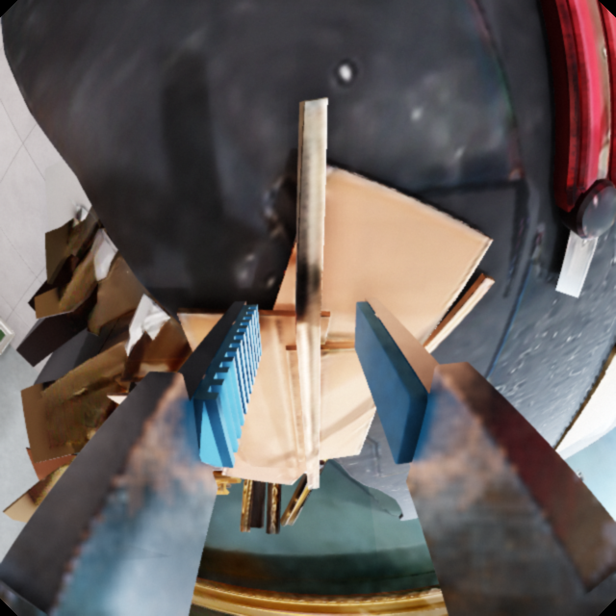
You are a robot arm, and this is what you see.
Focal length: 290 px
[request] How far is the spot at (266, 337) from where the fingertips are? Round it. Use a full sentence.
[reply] The spot at (266, 337) lies roughly 0.02 m from the fingertips.
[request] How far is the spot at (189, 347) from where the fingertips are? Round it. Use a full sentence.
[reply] The spot at (189, 347) lies roughly 0.20 m from the fingertips.
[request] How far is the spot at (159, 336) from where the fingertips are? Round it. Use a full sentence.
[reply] The spot at (159, 336) lies roughly 0.23 m from the fingertips.
